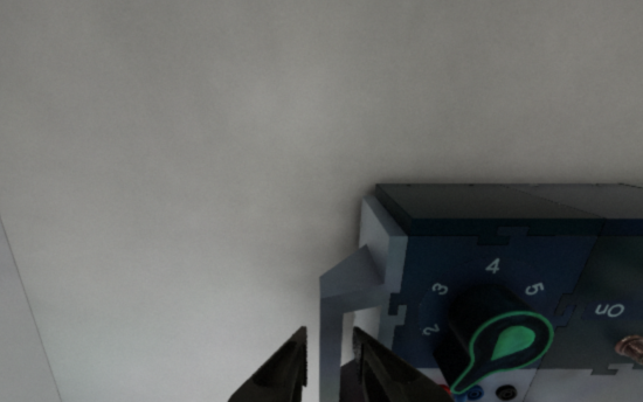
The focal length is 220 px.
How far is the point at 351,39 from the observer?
0.523 feet

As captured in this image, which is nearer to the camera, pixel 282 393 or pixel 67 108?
pixel 282 393

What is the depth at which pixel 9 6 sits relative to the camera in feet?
0.482

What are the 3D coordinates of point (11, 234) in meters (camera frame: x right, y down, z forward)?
(-0.294, 0.031, 0.200)

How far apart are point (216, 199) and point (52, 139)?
13.7 centimetres

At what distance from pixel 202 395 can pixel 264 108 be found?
1.155ft

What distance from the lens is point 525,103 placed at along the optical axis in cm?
17.6

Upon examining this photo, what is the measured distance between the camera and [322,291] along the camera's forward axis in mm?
137

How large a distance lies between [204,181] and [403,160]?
0.560ft

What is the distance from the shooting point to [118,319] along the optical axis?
23.4 cm

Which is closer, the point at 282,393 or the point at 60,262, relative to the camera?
the point at 282,393

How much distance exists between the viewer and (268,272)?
0.219m

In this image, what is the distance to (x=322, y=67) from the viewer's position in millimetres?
164

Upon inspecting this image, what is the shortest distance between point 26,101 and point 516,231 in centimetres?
34.7

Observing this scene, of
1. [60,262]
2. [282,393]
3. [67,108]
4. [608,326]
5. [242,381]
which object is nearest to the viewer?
[282,393]

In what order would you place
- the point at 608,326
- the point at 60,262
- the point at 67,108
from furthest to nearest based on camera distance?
the point at 60,262, the point at 67,108, the point at 608,326

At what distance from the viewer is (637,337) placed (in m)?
0.145

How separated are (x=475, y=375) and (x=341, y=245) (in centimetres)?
12.1

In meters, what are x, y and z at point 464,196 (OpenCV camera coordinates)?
(0.096, -0.003, 0.154)

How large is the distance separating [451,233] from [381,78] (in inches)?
4.74

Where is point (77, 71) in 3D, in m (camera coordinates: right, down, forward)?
(-0.182, -0.096, 0.160)

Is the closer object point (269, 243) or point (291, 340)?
point (291, 340)

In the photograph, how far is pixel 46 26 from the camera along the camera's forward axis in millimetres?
151
